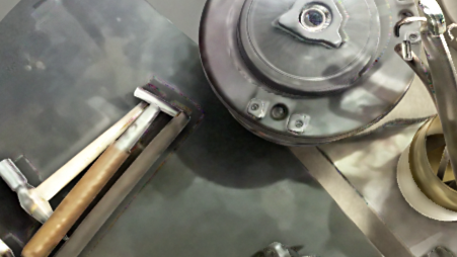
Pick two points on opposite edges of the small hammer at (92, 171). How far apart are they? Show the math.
Actual size: about 19.9 cm
Edge pixels: (23, 248), (160, 97)
Size in pixels = sqrt((160 - 23)^2 + (248 - 97)^2) = 204 px
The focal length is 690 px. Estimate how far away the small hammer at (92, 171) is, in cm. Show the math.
Distance = focal length * actual size / size in pixels = 690 * 19.9 / 204 = 67.3 cm
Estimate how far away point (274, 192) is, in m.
0.692
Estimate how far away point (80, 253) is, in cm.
69.6
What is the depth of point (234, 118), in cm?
71.1
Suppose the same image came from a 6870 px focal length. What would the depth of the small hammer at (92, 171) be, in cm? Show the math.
Distance = focal length * actual size / size in pixels = 6870 * 19.9 / 204 = 670.2 cm
